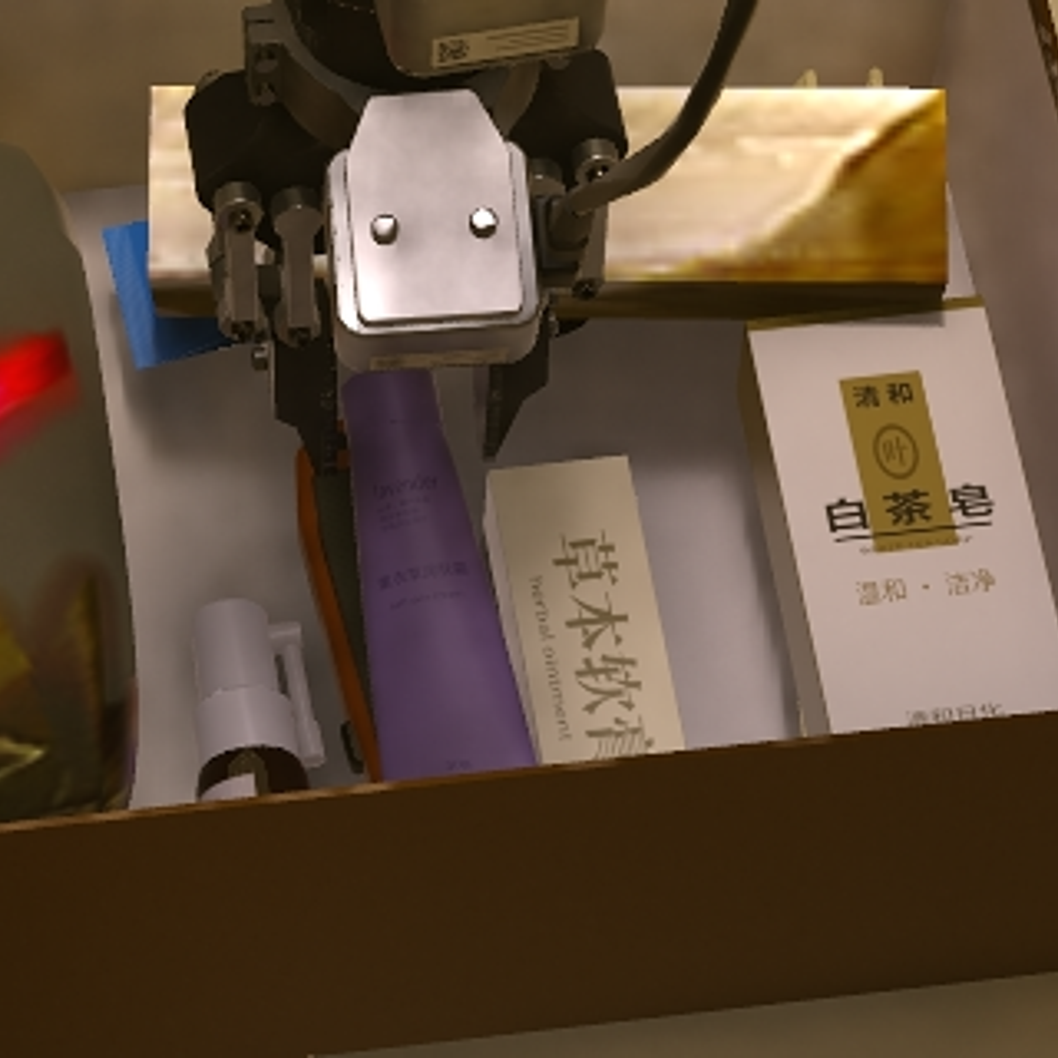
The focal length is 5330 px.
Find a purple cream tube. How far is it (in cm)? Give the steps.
Pixel: (414, 619)
Endpoints: (360, 580), (485, 565)
Size in pixels = sqrt((485 - 360)^2 + (580 - 565)^2) = 126 px
Physical size: about 2.9 cm
Depth = focal length * physical size / size in pixels = 5330 * 2.9 / 126 = 122.7 cm
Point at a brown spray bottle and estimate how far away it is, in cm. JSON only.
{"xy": [236, 772], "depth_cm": 119.5}
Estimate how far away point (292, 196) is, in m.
1.128
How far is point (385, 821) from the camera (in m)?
1.103
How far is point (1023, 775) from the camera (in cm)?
112.5
